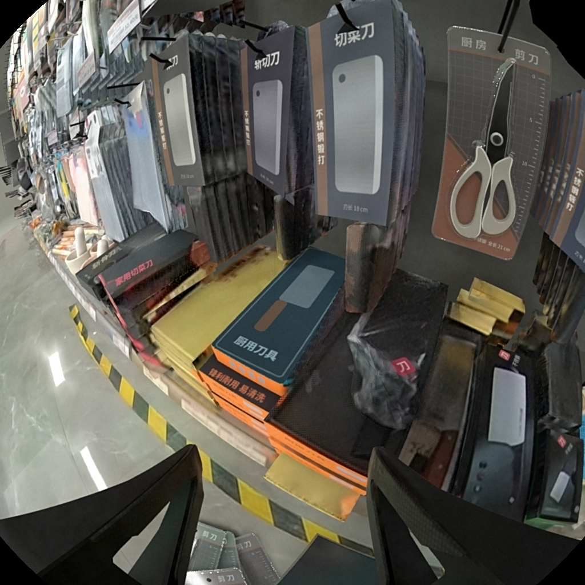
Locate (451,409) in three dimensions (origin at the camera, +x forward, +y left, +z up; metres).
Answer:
(0.305, -0.230, -0.169)

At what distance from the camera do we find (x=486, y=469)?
0.208 m

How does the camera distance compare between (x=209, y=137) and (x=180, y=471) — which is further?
(x=209, y=137)

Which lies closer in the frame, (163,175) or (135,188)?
(163,175)

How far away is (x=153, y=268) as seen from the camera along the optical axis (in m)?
0.337

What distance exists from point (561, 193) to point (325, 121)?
0.269 metres

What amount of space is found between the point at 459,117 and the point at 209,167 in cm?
30.3

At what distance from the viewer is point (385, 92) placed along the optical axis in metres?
0.156

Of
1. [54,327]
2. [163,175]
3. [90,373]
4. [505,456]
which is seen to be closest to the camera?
[505,456]

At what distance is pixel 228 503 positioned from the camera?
35.1 centimetres

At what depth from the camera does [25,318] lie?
77.4 centimetres

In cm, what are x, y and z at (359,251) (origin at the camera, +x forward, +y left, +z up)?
(27.3, -7.1, 4.4)

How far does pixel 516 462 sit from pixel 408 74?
45.6cm

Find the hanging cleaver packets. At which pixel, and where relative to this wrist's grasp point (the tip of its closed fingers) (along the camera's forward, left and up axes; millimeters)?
(279, 93), offset (150, 10, 282)

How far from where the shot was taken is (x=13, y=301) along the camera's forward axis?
89.7 centimetres

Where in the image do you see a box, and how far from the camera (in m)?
(501, 383), 0.296 m

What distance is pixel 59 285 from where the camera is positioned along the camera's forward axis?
955 mm

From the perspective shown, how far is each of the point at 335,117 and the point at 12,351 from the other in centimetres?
133.3

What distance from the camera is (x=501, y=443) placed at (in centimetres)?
22.7
